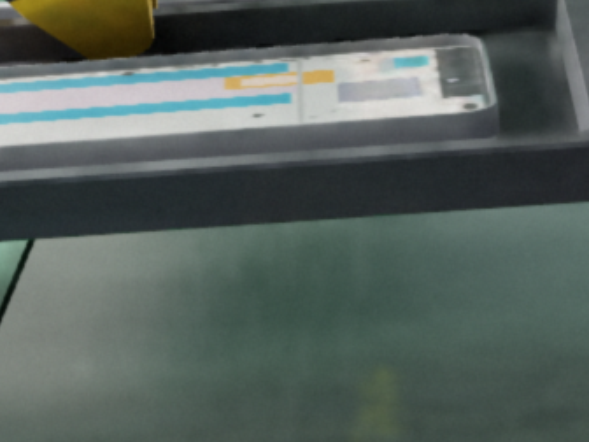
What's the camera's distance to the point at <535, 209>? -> The depth is 40.2 in.
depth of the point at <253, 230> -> It's about 40.4 in away.
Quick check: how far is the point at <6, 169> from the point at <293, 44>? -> Somewhere around 5.0 in.
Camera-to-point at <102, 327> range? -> I'd say 37.2 in.
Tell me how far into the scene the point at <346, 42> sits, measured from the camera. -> Depth: 38.6 in.
